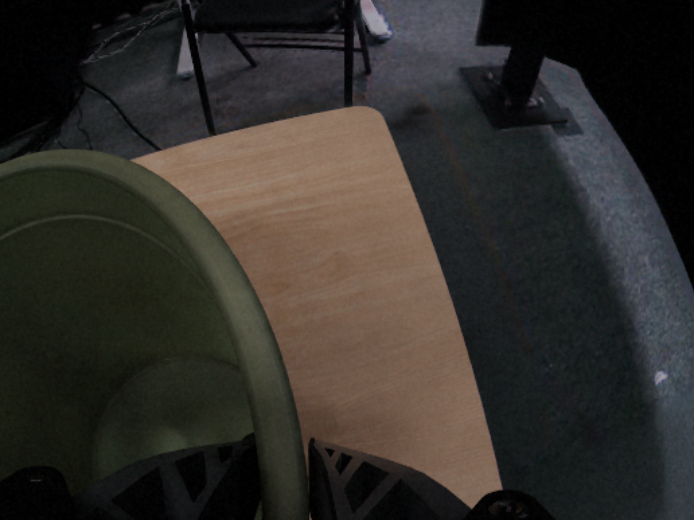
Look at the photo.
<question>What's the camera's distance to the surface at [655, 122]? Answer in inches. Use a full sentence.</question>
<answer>From the lens, the surface at [655, 122] is about 32 in away.</answer>
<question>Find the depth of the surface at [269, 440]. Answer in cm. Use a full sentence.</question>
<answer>From where the picture was taken, the surface at [269, 440] is about 7 cm away.</answer>
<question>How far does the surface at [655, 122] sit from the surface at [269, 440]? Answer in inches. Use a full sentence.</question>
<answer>In the real scene, the surface at [269, 440] and the surface at [655, 122] are separated by 46 in, point to point.</answer>
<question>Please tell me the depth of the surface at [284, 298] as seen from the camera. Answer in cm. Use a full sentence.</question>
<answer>From the viewpoint of this photo, the surface at [284, 298] is 33 cm away.</answer>
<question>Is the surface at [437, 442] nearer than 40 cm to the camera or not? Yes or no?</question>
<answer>yes</answer>
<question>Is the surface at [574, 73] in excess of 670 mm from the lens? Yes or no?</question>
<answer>yes</answer>
